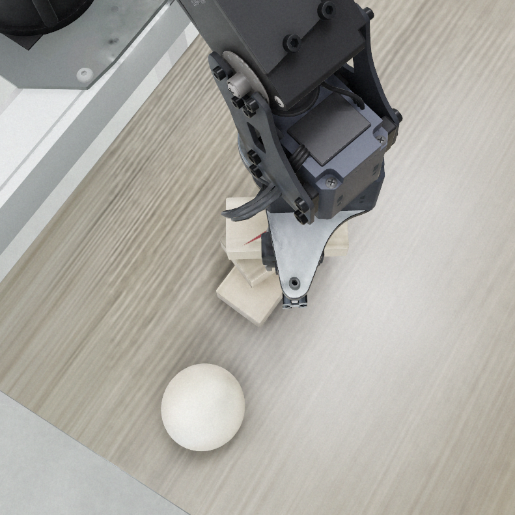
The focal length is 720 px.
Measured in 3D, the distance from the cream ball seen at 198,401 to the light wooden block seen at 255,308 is 6.2cm.
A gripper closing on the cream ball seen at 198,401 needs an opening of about 4.0cm.
